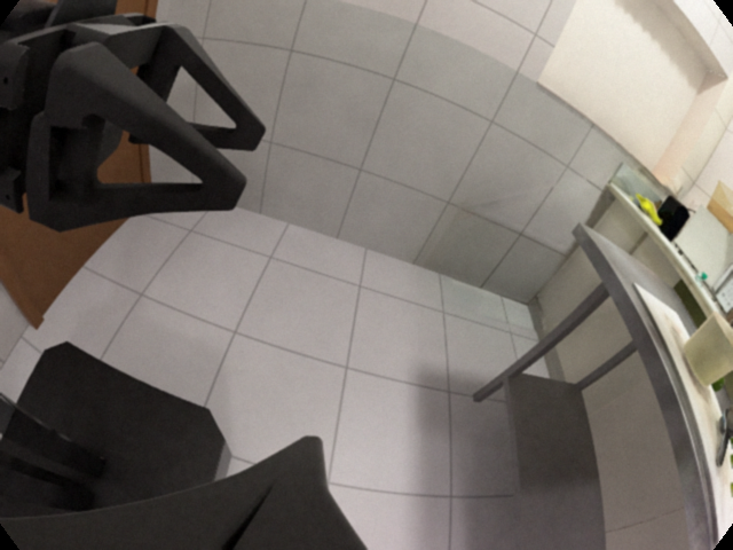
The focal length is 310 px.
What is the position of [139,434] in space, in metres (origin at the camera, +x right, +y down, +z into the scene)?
(-0.526, 0.369, 0.499)

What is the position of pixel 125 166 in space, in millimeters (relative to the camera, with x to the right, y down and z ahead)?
(-1119, -502, 1043)

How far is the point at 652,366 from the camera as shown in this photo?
1.197 ft

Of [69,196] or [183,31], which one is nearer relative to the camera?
[69,196]

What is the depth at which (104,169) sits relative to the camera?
0.907 meters

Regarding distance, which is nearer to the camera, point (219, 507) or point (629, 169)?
point (219, 507)

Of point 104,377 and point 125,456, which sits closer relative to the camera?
point 125,456

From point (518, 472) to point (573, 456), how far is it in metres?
0.309

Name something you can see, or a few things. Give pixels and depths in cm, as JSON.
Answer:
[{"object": "white cutting board", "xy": [674, 330], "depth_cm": 43.7}, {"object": "cream container", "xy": [703, 350], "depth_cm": 32.6}]

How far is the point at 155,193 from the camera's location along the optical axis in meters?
0.087

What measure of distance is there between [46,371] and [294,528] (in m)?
0.978

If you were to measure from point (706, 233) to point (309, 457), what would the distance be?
1604 millimetres

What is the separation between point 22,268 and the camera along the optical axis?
574 millimetres

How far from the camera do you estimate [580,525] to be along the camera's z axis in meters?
0.607

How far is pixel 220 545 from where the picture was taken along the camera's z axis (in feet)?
0.065

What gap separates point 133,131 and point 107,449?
78.0 centimetres

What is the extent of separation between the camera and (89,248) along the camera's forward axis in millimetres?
960

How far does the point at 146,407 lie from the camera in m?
0.550
